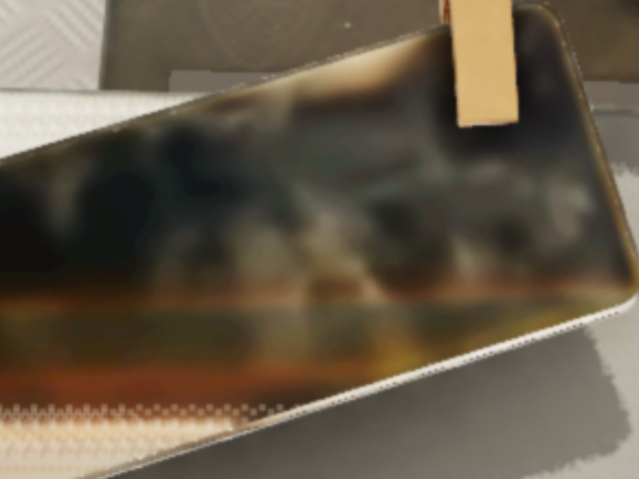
Q: Guess how far the dark rectangular slab @ (198, 306) is from the lens. Answer in millimetres.
A: 915 millimetres.
Q: Guess how far the spot at pixel (332, 117) is from the lens. Answer in millimetres.
A: 923 millimetres.
Q: Guess how far the spot at pixel (567, 363) is from the lens. Answer in millimetres.
A: 962 millimetres.
Q: Guess how far the spot at pixel (222, 102) is from the lens. Answer in millimetres.
A: 922 millimetres.
